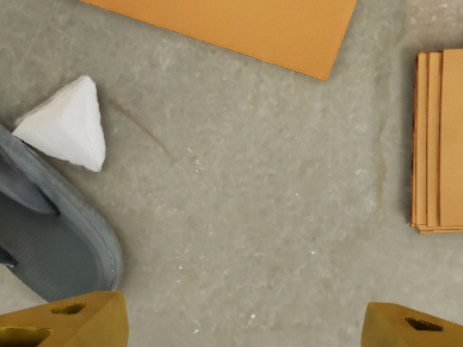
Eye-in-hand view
What two moves in the plane perpendicular to the gripper's axis would put the TCP in line with the brown sheet located at 285,13? Answer in a sentence.
=> Adjust 0.021m to the right and 0.037m up.
Is 0.12m more than the distance from the fingertips to the white foam chunk located at 75,117?
=> no
Estimate the distance from the fingertips to pixel 24,253. Answer in a sentence.
=> The fingertips are 0.278m from pixel 24,253.
What forward distance along the gripper's pointing direction separates the fingertips from the brown sheet located at 285,13? Tell me briefly.
=> 0.268m more.
